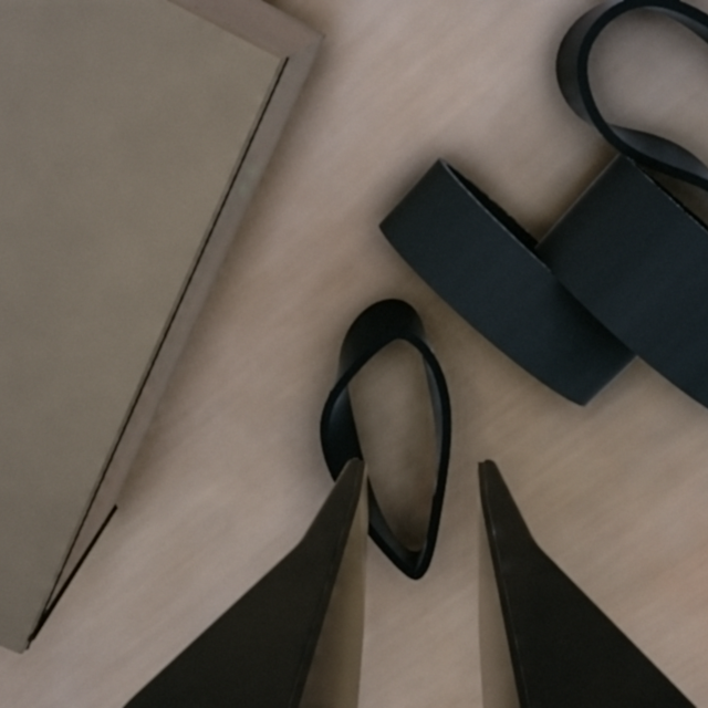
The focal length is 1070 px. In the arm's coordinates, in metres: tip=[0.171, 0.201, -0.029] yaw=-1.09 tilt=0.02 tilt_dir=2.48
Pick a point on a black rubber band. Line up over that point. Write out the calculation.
Black rubber band: at (367, 337)
Spot straight below the gripper: (428, 416)
Gap right in the image: about -0.011 m
Gap up in the image: about 0.019 m
Image right, in the arm's axes = (cos(yaw), sin(yaw)) = (cos(-1.09), sin(-1.09)) = (0.462, -0.887)
Image up, in the arm's axes = (-sin(yaw), cos(yaw)) = (0.887, 0.462)
Move = gap right * image right + gap up * image up = -0.011 * (0.462, -0.887) + 0.019 * (0.887, 0.462) = (0.012, 0.019) m
Goal = tip + move = (0.171, 0.201) + (0.012, 0.019) = (0.183, 0.220) m
Length of the move = sqrt(0.012^2 + 0.019^2) = 0.022 m
Lined up before the move (within 0.02 m)? 0.022 >= 0.02, so no
